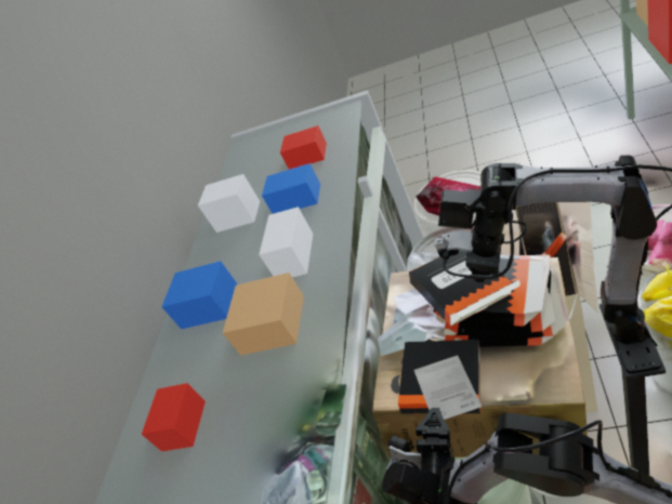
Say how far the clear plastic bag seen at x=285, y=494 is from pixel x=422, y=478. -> 28.2 cm.
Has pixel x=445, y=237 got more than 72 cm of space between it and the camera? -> Yes.
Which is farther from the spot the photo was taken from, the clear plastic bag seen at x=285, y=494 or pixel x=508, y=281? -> Pixel x=508, y=281.
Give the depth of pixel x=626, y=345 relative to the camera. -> 122.8 cm.
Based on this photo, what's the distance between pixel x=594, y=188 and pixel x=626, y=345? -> 45.1 cm.
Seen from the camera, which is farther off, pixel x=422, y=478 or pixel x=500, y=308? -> Pixel x=500, y=308.
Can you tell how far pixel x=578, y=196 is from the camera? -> 99.2 cm.
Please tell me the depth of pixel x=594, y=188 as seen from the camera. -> 97.2 cm.
